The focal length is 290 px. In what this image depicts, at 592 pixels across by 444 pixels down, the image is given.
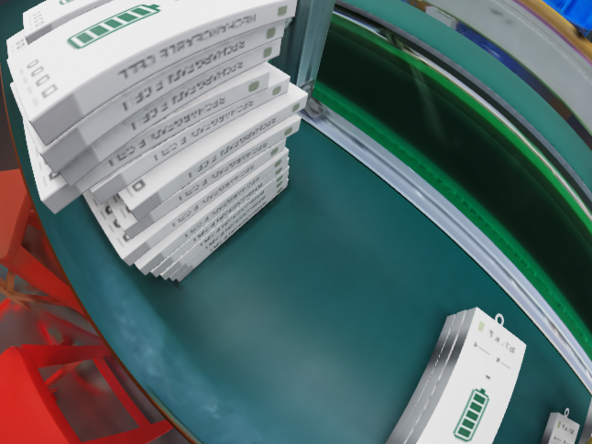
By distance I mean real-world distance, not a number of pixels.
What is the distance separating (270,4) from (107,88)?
83mm

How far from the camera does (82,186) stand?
102 millimetres

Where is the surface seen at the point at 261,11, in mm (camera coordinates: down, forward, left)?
(-96, 105, 15)

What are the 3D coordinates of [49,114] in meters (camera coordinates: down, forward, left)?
(-0.033, 0.061, 0.077)

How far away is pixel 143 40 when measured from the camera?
3.09 inches

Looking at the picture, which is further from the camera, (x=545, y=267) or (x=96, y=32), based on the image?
(x=545, y=267)

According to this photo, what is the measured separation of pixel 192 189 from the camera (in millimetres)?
154

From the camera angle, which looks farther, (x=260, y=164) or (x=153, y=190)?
(x=260, y=164)

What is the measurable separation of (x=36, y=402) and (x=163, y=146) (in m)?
0.556

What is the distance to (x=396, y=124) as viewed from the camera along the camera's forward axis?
0.368 meters

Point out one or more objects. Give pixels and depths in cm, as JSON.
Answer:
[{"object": "red stool", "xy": [40, 418], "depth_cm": 27.2}, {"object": "orange stool", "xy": [5, 215], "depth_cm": 44.9}]

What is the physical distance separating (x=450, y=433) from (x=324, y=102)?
0.391 m

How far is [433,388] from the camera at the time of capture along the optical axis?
178 millimetres

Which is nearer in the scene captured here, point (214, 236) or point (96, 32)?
point (96, 32)

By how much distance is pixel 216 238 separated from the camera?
0.215 meters

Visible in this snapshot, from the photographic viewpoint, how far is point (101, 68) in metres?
0.069

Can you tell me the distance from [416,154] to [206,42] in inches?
12.47

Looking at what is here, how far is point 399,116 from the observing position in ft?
1.239
